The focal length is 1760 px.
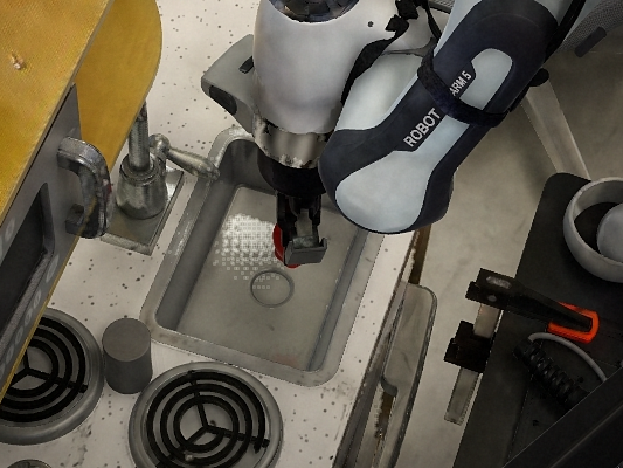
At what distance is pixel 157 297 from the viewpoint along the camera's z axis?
5.259 ft

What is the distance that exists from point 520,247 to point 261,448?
88.0cm

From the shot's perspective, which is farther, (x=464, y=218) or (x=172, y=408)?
(x=464, y=218)

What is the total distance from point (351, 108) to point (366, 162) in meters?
0.06

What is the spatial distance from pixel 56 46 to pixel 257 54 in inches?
6.55

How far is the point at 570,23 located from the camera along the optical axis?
1.10 meters

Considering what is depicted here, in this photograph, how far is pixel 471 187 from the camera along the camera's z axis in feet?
7.78

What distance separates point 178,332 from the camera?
158.4 centimetres

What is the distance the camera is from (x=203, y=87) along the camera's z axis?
1.42 metres

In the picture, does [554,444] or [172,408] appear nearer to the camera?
[554,444]

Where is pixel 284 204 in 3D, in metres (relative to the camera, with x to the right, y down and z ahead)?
(-0.023, -0.025, 1.483)

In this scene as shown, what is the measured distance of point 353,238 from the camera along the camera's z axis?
1.73 metres

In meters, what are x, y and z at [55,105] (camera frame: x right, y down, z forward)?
(-0.174, -0.087, 1.197)

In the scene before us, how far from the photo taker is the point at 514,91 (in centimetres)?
115.7

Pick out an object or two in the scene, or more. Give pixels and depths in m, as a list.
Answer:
- black handheld connector [576,394]: 1.370 m
- tap lever [184,158]: 1.643 m
- grey cylinder [130,348]: 1.506 m

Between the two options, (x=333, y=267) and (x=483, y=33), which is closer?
(x=483, y=33)

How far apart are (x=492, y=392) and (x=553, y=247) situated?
0.500ft

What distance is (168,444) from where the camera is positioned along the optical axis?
1507mm
